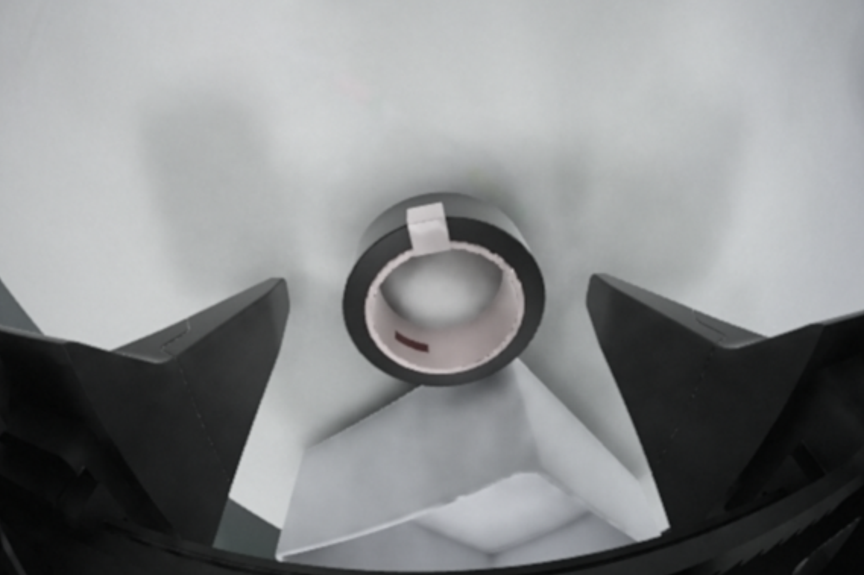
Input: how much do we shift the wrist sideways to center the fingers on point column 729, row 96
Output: right 93 millimeters
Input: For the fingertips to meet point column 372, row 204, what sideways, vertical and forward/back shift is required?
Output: left 19 millimeters; up 22 millimeters; forward 12 millimeters
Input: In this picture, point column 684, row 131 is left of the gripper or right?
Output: right
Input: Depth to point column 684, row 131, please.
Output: roughly 101 millimeters
